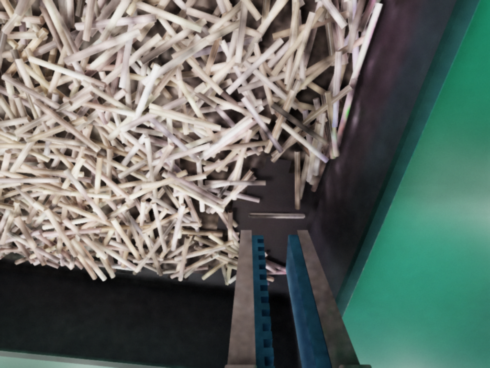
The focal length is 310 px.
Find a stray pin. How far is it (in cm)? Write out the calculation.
Location: (271, 215)
Endpoints: (248, 215), (304, 215)
Size in pixels = 304 - 248 = 56 px
Real size ≈ 2.5 cm
Depth = focal length × real size / size in pixels = 310 × 2.5 / 56 = 13.8 cm
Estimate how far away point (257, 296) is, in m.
0.079
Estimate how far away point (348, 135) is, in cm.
11.3
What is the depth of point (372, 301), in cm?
16.6
